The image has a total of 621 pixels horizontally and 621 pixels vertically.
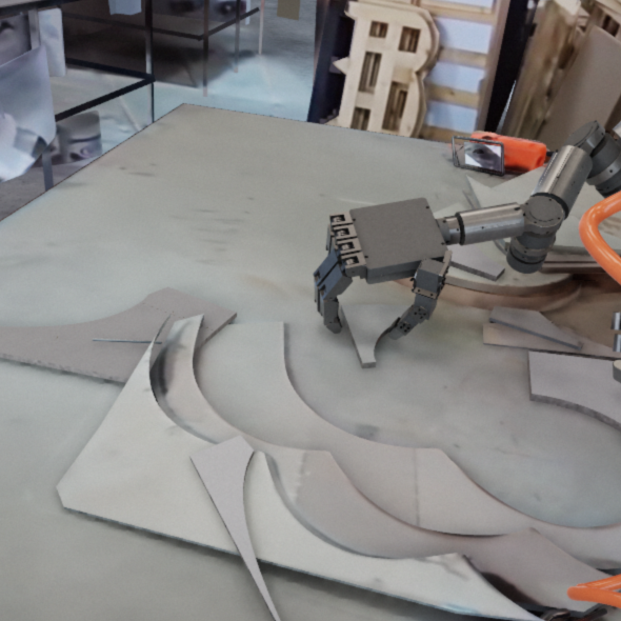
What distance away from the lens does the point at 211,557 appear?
2.516ft

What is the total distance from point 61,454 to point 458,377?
0.553 meters

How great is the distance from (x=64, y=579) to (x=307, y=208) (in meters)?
1.021

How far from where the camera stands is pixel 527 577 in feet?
2.477

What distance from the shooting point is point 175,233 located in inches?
56.64

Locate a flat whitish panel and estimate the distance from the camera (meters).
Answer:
(126,456), 0.859 meters

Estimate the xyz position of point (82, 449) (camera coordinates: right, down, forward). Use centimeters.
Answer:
(-27.0, 16.5, 88.9)

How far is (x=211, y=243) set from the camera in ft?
4.631

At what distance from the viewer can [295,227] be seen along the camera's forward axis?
1508 mm

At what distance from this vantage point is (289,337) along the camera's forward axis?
45.18 inches

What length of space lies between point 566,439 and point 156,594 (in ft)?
1.839

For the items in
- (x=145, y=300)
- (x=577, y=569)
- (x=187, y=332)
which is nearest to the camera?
(x=577, y=569)

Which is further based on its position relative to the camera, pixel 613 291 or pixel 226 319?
pixel 613 291

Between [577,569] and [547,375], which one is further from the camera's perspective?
[547,375]

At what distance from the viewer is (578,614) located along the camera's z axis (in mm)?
727

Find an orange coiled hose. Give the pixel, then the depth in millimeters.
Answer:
[609,206], 460 millimeters

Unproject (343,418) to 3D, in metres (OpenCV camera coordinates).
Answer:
(0.043, 0.141, 0.985)

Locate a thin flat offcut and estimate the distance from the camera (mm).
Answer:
(503, 336), 1198 mm

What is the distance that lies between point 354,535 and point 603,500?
31.9 cm

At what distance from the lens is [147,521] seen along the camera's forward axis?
0.786 metres

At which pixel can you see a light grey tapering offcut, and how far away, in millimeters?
(223, 457), 848 millimeters
